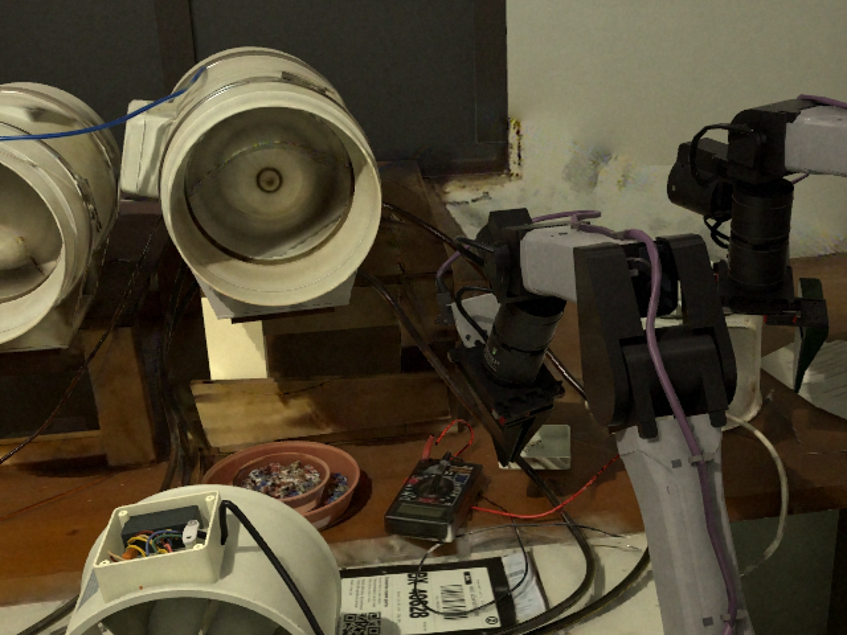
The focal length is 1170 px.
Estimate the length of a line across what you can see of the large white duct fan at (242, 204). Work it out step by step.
Actual span ≈ 20.4 cm
Edges: (179, 252), (357, 121)
Span in the image = sqrt((357 - 179)^2 + (252 - 121)^2) = 221 px
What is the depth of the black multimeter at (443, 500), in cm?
121.6
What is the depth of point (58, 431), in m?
1.41
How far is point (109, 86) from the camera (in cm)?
170.8
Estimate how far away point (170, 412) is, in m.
1.41
